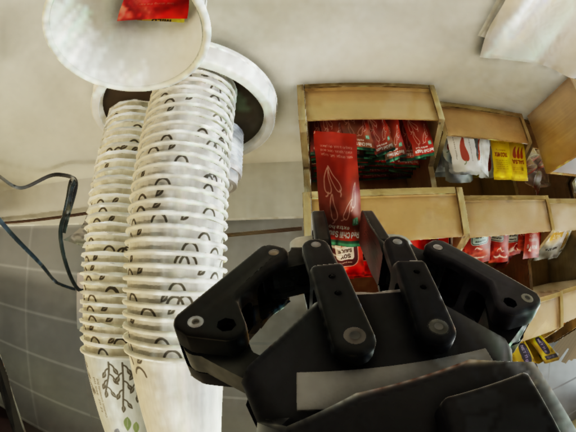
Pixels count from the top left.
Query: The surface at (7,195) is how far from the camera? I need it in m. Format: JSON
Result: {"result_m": 0.534}
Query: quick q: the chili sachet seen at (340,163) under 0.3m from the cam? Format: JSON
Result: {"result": true}
